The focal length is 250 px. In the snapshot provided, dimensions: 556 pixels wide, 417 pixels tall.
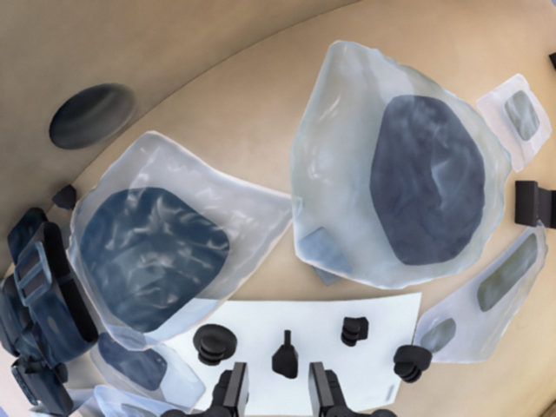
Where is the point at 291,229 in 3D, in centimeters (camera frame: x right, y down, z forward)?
(0.8, 1.2, 14.2)

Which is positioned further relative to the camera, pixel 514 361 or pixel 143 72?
pixel 514 361

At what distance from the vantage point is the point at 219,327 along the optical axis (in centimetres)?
14.1

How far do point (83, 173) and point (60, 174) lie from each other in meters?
0.02

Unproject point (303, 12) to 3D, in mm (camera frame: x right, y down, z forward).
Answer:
(16, -121, 120)

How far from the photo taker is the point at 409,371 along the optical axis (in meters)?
0.12

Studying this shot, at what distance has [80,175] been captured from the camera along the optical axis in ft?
0.46

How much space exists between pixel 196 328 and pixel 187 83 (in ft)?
0.51

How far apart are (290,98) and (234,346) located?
0.15m

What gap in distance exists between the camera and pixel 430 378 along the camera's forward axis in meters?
0.15

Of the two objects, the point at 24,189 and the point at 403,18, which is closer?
the point at 24,189

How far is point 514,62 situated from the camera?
126mm

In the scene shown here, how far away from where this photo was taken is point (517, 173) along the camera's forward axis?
13.6 centimetres

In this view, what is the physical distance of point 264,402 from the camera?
5.98 inches

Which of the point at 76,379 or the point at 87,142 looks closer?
the point at 87,142

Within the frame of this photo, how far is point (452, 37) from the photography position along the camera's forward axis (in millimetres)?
127

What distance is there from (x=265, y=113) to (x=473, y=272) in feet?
0.61
